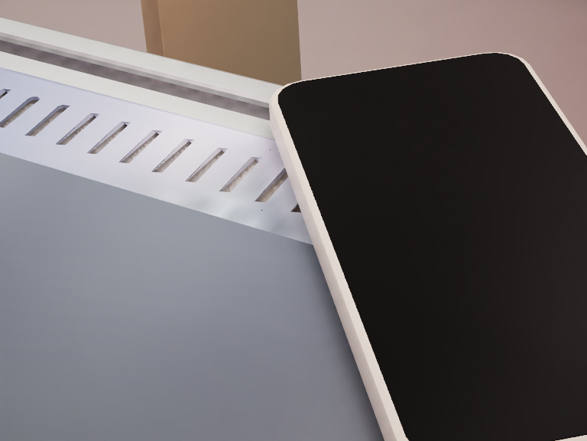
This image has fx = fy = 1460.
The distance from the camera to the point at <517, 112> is 15.7 inches.
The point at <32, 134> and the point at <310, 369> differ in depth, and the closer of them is the point at <310, 369>.
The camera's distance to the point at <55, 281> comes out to 14.5 inches.
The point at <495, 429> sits 11.8 inches from the camera.
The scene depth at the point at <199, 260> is 14.6 inches.
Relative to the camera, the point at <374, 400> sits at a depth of 12.4 inches.
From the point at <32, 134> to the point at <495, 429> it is 7.4 inches.
